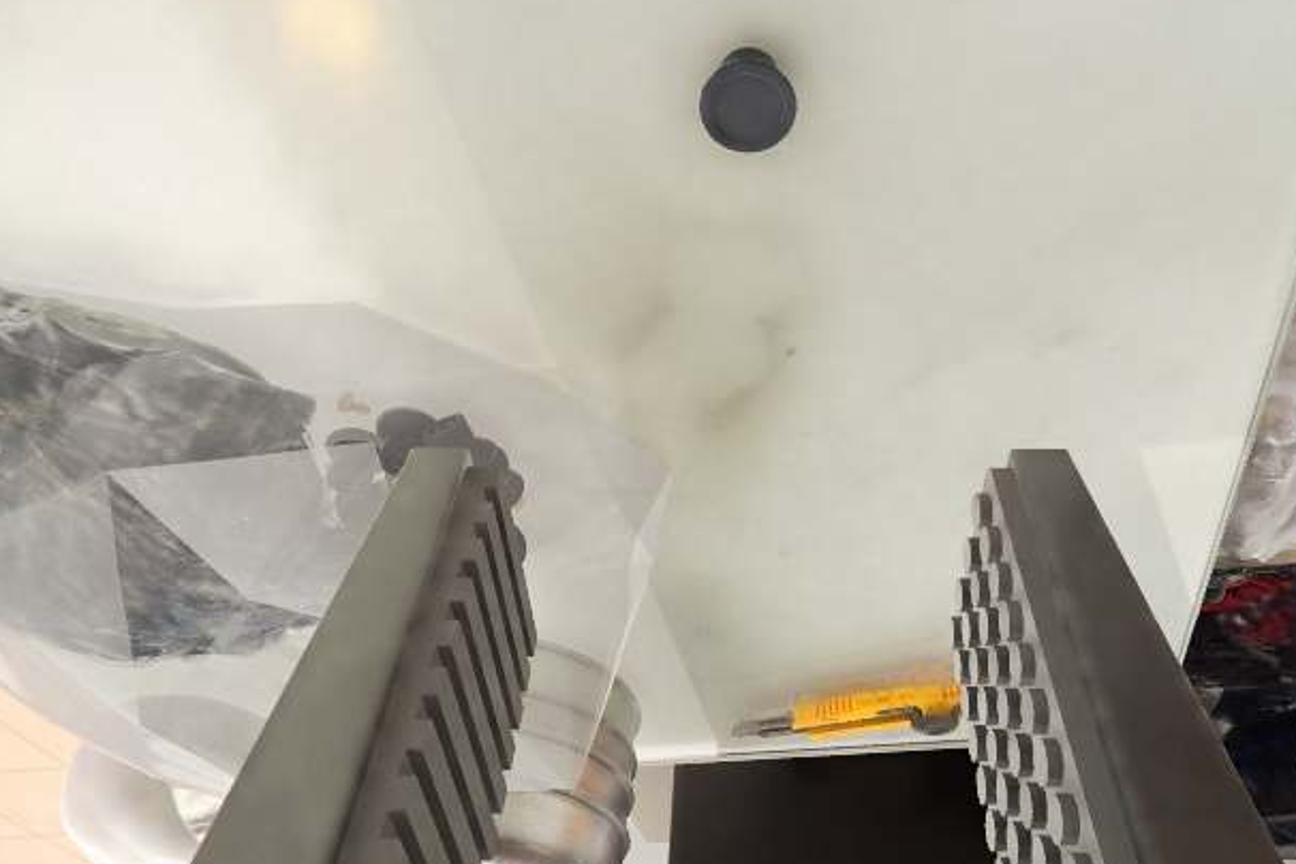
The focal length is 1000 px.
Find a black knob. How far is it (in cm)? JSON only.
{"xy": [743, 122], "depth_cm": 25.5}
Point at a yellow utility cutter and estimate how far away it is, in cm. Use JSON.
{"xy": [931, 696], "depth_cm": 48.0}
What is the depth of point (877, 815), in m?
1.338
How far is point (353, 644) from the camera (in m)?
0.067
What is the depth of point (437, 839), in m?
0.065
